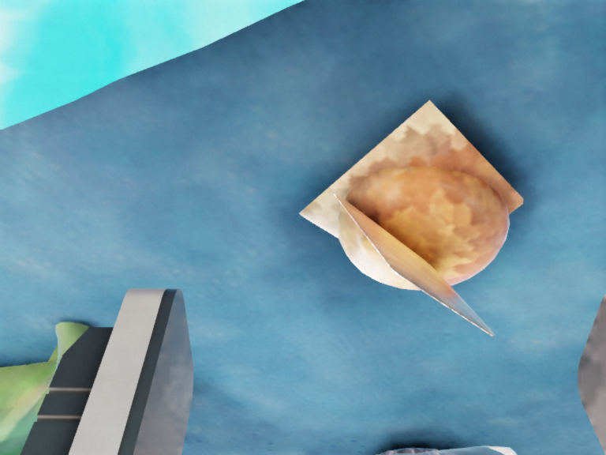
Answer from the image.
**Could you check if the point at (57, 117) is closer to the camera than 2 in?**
no

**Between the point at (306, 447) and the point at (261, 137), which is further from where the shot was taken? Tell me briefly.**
The point at (306, 447), I'd say.

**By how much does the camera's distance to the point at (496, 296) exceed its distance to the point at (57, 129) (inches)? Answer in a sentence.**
My estimate is 1.4 in.

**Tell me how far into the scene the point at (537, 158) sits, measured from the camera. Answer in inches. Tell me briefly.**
Estimated at 4.4 in.

